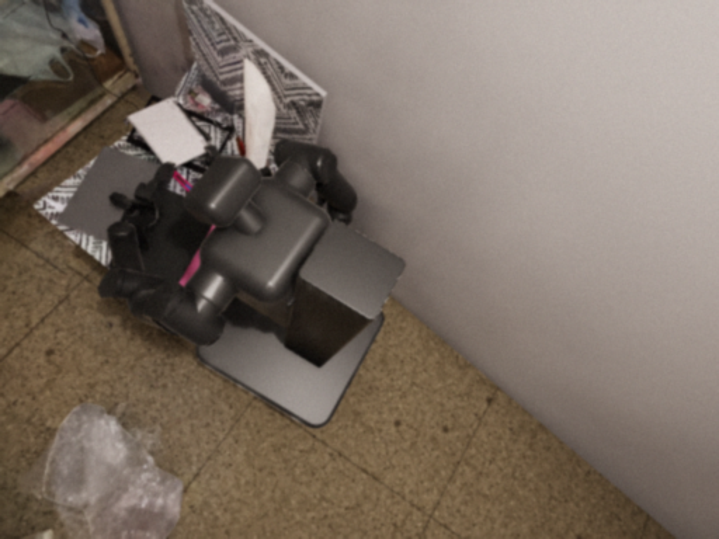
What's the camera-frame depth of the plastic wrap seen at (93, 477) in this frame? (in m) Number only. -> 1.78
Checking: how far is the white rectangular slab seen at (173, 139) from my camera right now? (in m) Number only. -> 1.60
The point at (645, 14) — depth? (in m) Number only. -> 0.72
